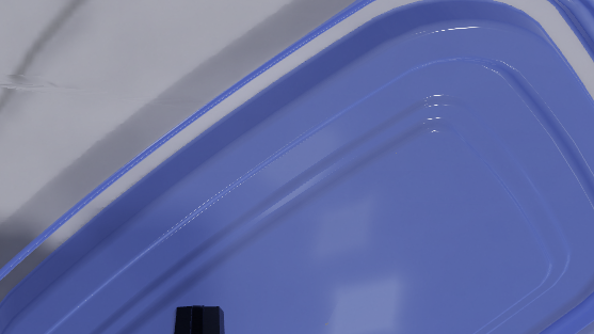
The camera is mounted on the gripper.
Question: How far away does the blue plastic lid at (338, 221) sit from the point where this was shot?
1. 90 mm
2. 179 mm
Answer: 2

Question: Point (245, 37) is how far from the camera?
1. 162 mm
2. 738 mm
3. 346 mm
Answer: 1

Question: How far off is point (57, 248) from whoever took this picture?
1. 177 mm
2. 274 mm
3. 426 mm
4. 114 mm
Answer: 1

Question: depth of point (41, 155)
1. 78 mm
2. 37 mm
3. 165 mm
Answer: 3

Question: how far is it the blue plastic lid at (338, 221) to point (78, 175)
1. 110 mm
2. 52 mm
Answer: 2

